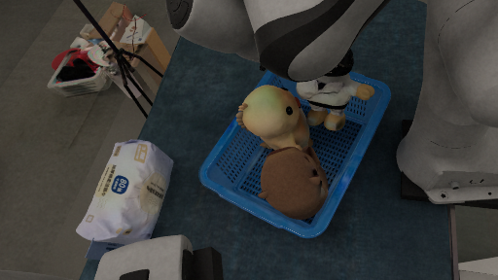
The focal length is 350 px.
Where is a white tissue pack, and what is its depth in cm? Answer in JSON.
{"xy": [142, 172], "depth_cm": 69.1}
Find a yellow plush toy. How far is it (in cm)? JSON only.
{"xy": [267, 108], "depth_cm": 63.3}
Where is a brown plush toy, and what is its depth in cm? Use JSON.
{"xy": [300, 186], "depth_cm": 55.6}
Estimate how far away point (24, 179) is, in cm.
184.8
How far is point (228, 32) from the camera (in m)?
0.404
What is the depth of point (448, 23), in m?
0.410
